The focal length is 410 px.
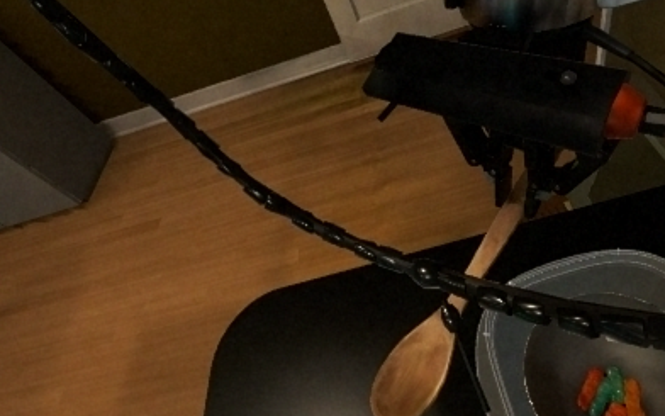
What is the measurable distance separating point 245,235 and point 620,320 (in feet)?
5.088

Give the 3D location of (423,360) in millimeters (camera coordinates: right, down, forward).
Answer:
(76, 115, 313)

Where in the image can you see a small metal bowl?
(553, 372)

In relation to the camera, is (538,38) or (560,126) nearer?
(560,126)

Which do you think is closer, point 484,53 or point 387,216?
point 484,53

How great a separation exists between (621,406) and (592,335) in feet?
0.712

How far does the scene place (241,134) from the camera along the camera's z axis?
2030mm

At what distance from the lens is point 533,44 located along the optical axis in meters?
0.212

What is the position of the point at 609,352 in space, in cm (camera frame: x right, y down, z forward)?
(23.2, 11.7, 30.7)

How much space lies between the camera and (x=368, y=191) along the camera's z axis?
1.507 m

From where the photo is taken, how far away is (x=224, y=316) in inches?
56.94

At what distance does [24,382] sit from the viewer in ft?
5.362

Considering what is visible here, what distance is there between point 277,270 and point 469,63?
4.342 ft

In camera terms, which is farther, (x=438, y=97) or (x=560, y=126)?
(x=438, y=97)

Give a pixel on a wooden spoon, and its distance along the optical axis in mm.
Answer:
(418, 352), 317 mm

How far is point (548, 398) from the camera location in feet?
0.988

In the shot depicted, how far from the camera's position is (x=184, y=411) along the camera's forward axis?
1.309 metres

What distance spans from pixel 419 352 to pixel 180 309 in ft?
4.482

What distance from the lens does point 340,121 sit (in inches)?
71.20
